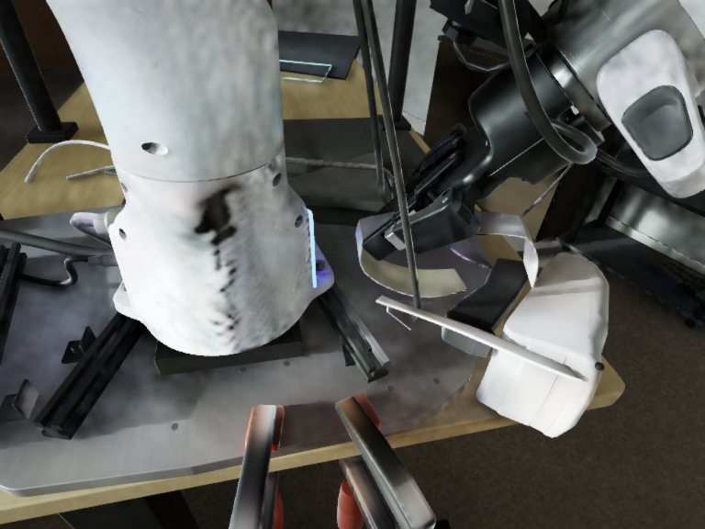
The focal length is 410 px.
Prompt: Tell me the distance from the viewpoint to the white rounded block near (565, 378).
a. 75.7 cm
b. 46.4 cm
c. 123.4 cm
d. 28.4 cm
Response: d

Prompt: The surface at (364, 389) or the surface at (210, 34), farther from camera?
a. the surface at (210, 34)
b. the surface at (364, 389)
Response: b

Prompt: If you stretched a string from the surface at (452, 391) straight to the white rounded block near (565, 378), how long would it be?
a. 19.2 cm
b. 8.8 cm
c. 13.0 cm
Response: b

